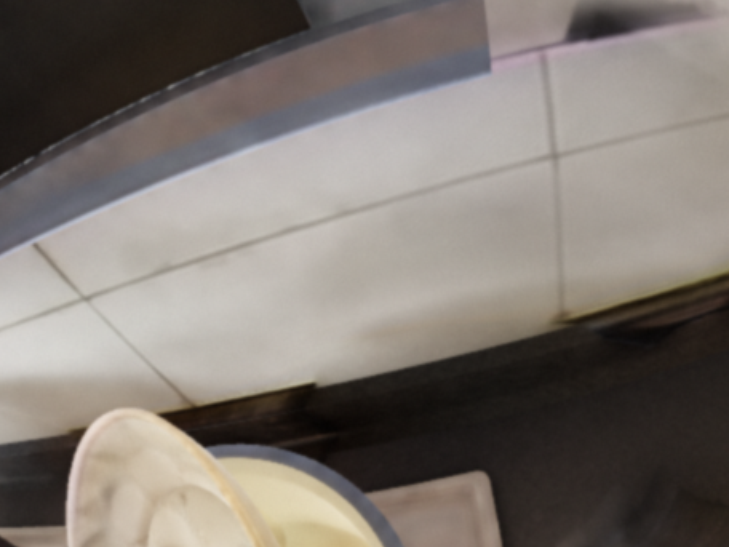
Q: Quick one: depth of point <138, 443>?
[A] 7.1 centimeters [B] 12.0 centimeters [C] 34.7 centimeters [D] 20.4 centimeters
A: [D] 20.4 centimeters
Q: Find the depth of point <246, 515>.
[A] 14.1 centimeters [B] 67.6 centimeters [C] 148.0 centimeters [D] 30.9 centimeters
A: [A] 14.1 centimeters
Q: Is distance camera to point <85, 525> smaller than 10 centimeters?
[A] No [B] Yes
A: [A] No
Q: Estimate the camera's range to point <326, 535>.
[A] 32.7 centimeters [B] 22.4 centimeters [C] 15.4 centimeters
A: [A] 32.7 centimeters
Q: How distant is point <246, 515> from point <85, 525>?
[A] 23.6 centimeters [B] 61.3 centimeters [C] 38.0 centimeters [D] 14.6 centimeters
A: [D] 14.6 centimeters
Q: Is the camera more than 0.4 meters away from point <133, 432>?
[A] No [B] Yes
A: [A] No
